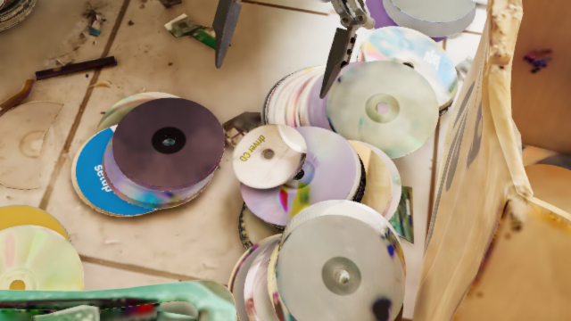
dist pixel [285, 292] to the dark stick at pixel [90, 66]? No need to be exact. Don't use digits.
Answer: Forty centimetres
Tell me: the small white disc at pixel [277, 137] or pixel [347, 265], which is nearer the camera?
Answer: Pixel [347, 265]
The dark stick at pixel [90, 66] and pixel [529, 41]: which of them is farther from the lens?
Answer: The dark stick at pixel [90, 66]
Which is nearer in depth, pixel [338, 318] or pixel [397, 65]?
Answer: Pixel [338, 318]
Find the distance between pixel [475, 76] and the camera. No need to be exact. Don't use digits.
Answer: Seventy-six centimetres
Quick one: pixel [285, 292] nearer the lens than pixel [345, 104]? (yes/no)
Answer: Yes
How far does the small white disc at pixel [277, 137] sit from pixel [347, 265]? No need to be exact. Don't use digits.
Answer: Eighteen centimetres
